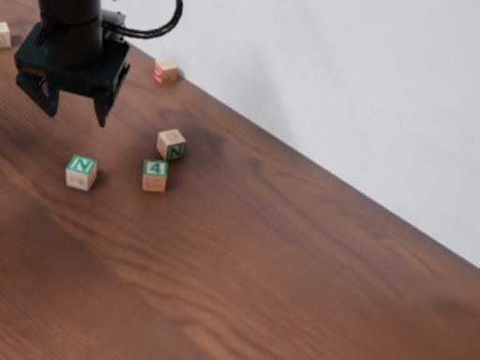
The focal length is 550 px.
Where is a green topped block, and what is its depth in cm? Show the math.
Position in the image: (156, 172)
Endpoints: (153, 191), (156, 160)
Apparent size = sqrt((156 - 153)**2 + (191 - 160)**2) = 31 px
Real size ~ 4.1 cm
Distance = focal length * real size / apparent size = 550 * 4.1 / 31 = 72.7 cm
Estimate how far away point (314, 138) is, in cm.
81.6
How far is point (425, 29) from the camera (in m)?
0.64
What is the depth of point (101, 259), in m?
0.64
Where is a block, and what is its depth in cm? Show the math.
Position in the image: (82, 172)
Endpoints: (76, 188), (85, 157)
Apparent size = sqrt((85 - 76)**2 + (188 - 157)**2) = 32 px
Real size ~ 4.1 cm
Distance = focal length * real size / apparent size = 550 * 4.1 / 32 = 70.5 cm
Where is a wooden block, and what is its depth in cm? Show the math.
Position in the image: (162, 67)
Endpoints: (153, 73), (178, 68)
Apparent size = sqrt((178 - 153)**2 + (73 - 68)**2) = 25 px
Real size ~ 4.4 cm
Distance = focal length * real size / apparent size = 550 * 4.4 / 25 = 96.8 cm
